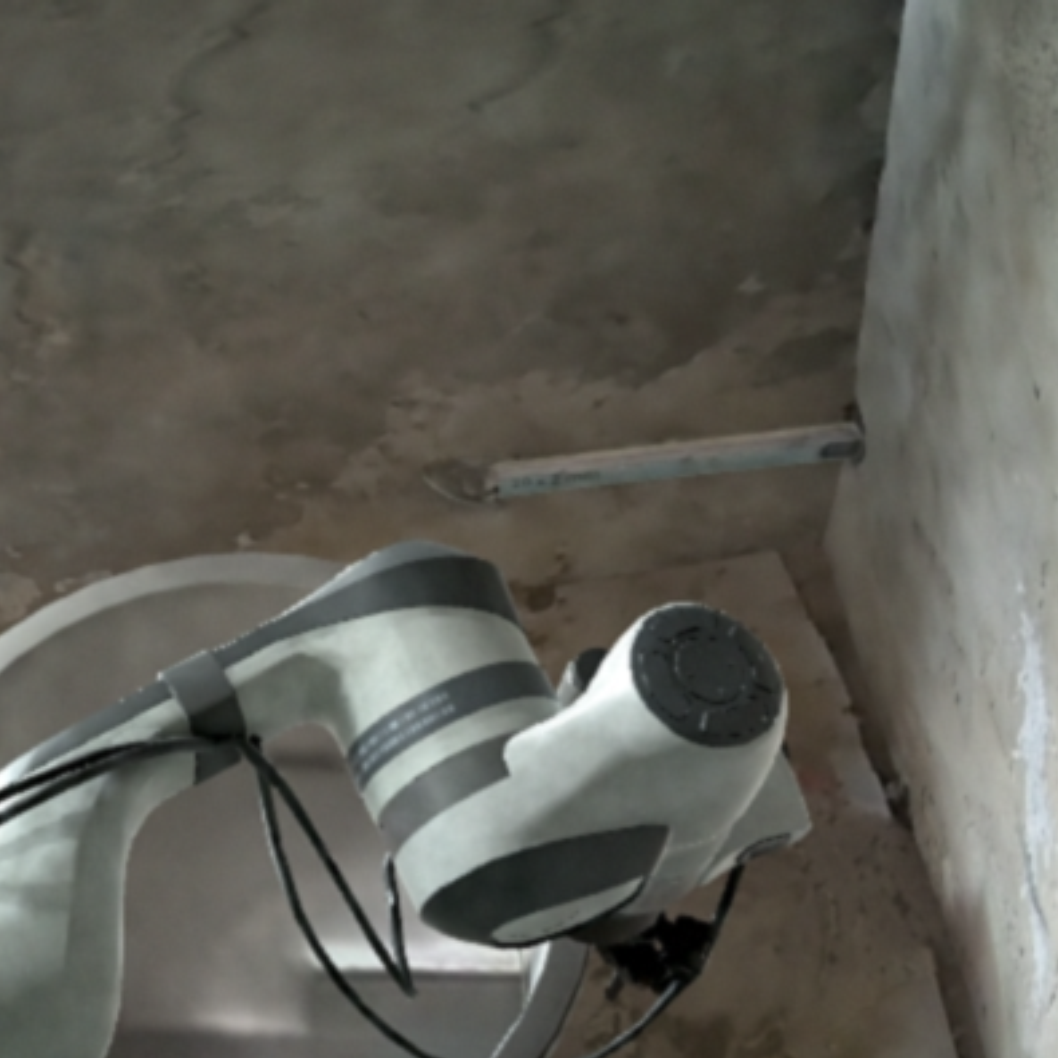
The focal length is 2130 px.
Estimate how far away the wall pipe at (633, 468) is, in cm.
151.4
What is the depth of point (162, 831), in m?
1.571
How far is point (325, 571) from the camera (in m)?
1.431
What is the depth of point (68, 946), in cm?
82.9
